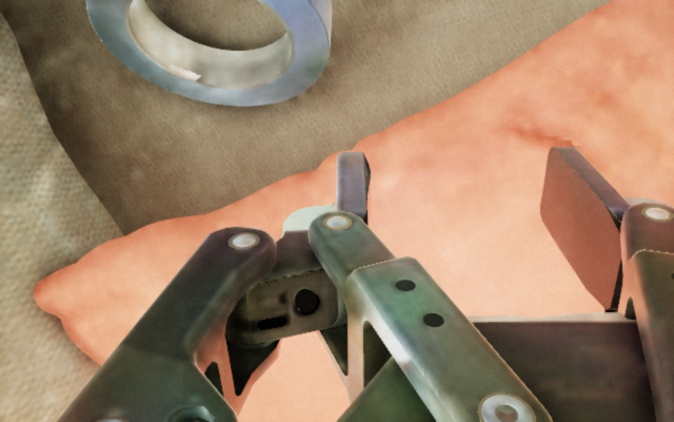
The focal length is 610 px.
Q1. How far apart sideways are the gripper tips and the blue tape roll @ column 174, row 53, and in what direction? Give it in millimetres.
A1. 112 millimetres left

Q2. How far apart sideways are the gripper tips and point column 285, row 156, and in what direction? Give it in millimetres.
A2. 59 millimetres left

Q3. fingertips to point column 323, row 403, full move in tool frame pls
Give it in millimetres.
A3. 37 millimetres left, 110 millimetres down and 24 millimetres forward

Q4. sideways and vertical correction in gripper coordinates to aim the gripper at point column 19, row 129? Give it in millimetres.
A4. 173 millimetres left and 26 millimetres down

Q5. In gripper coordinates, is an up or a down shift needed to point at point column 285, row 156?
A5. down

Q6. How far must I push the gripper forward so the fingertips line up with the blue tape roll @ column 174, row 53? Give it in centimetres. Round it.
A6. 16 centimetres

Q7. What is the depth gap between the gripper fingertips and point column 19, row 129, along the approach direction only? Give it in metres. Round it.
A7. 0.11 metres

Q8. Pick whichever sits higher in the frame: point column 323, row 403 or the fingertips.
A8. the fingertips

